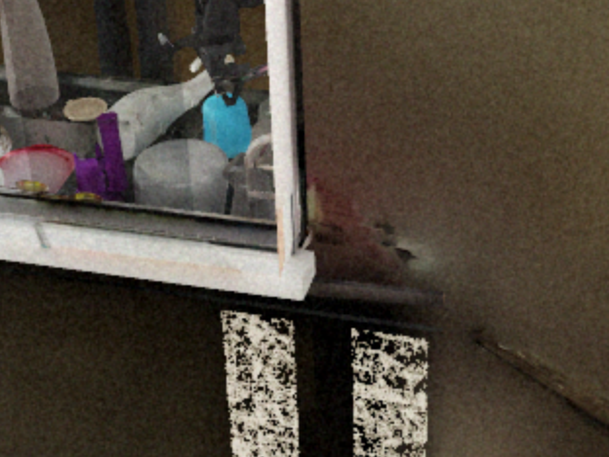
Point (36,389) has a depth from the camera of 2.4 m.
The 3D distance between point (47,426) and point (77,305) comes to 0.3 m.
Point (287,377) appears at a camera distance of 2.2 m.
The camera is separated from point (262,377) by 2.3 m.
